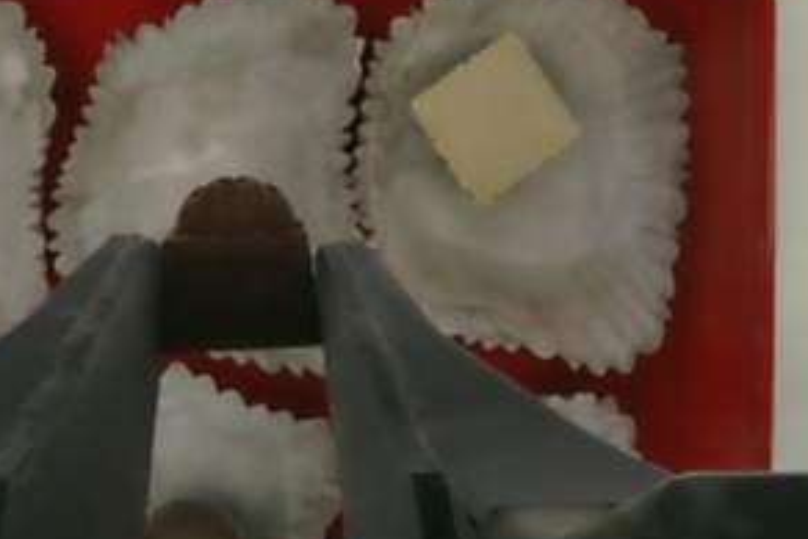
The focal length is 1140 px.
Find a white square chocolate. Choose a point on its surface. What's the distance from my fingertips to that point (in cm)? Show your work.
Where the fingertips would meet: at (238, 218), depth ≈ 14.5 cm
White square chocolate: at (499, 92), depth ≈ 24.1 cm
Ahead = object depth − fingertip depth = 24.1 − 14.5 = 9.6 cm
Right of the fingertips ≈ 5.2 cm
Down from the fingertips ≈ -2.4 cm
Total distance = √(ahead² + right² + down²) = √(9.6² + 5.2² + (-2.4)²) = 11.2 cm
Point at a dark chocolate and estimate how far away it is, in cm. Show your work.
Position in the image: (217, 258)
Opposite edges: (230, 177), (239, 350)
Span in pixels = √((239 − 230)² + (350 − 177)²) = 173 px
Actual span ≈ 2.3 cm
Distance from the camera = focal length × actual span / span in pixels = 1140 × 2.3 / 173 = 15.2 cm
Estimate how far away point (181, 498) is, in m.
0.245
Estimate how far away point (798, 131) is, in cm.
26.6
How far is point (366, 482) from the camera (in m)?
0.107
